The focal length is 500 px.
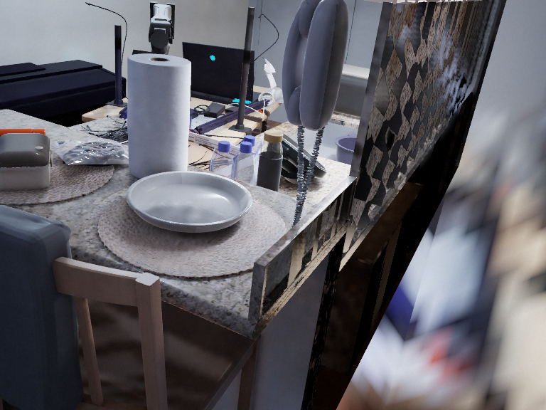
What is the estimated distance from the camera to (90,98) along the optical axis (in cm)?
293.0

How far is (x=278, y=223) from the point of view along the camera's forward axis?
1.099 meters

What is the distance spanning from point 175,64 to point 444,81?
1.273m

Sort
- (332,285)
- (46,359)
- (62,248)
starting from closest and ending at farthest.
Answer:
(62,248), (46,359), (332,285)

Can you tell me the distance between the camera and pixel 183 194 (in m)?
1.167

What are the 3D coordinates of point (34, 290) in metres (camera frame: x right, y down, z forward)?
(-0.344, 0.124, 0.722)

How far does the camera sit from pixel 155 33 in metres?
1.596

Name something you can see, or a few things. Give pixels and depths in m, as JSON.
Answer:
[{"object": "paper towel roll", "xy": [151, 102], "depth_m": 1.152}, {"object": "round dish", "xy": [193, 212], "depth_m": 1.092}, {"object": "dark bottle", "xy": [270, 159], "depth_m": 1.332}]

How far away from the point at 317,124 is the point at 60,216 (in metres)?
0.586

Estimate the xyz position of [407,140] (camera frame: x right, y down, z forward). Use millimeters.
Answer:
(434, -207, 1609)

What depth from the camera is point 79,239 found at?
961 millimetres

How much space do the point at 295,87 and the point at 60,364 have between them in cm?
58.1

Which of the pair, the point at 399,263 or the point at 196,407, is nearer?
the point at 196,407

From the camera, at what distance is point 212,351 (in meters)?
1.160

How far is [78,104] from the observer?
9.391ft

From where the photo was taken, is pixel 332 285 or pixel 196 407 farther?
pixel 332 285

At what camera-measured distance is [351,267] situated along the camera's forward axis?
1.750 meters

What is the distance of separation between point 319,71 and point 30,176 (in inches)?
28.13
